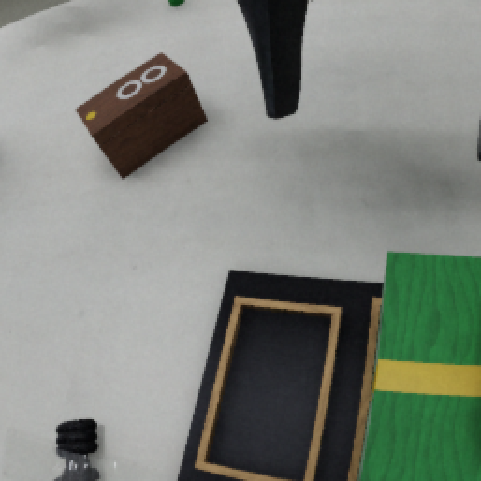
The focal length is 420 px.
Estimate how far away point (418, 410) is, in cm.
11.3
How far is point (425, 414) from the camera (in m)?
0.111
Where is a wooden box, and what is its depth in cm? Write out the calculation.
Position in the image: (139, 113)
Edge pixels: (97, 145), (190, 80)
Size in pixels = √((190 - 97)² + (145 - 80)²) = 113 px
True size ≈ 7.6 cm
Distance from the camera = focal length · true size / size in pixels = 420 · 7.6 / 113 = 28.2 cm
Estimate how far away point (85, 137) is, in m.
0.332
